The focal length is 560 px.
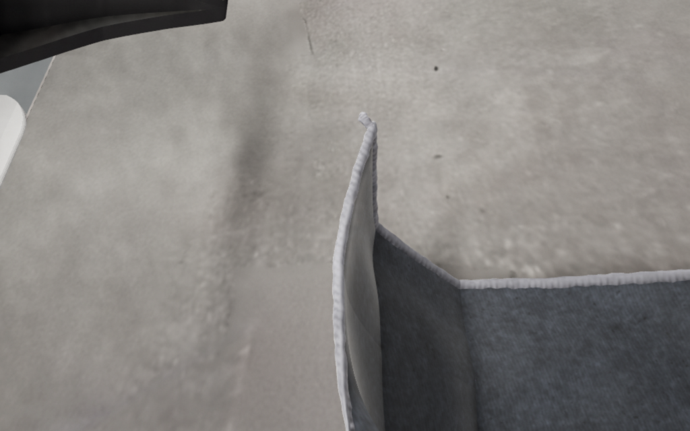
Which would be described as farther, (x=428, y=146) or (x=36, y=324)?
(x=428, y=146)

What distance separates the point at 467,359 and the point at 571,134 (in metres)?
0.156

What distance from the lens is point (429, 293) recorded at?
0.249m

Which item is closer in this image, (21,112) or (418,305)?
(418,305)

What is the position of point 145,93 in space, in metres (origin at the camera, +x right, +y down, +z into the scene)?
(-0.127, -0.078, 0.359)

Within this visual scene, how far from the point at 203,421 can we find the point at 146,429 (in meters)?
0.024

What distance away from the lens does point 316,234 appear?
0.962 feet

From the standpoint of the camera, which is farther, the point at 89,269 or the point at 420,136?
the point at 420,136

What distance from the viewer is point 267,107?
1.139 feet

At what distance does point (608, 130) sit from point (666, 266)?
0.294ft

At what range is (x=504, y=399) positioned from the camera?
0.770 ft

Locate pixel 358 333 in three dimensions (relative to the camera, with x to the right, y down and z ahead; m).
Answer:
(0.004, 0.038, 0.182)

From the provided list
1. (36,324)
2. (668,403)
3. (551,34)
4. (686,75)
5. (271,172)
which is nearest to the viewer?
(668,403)

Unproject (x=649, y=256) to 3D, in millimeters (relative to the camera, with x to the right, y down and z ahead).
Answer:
(150, 20, 277)

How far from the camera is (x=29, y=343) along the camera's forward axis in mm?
266

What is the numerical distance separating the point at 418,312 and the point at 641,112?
0.201 metres

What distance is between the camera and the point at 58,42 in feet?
0.587

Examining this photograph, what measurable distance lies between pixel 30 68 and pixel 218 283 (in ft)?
5.043

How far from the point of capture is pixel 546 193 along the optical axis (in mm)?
301

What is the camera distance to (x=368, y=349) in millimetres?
191

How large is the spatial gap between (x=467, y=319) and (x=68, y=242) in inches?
8.24

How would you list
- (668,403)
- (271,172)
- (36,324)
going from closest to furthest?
(668,403) < (36,324) < (271,172)

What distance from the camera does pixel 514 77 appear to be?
1.154 feet
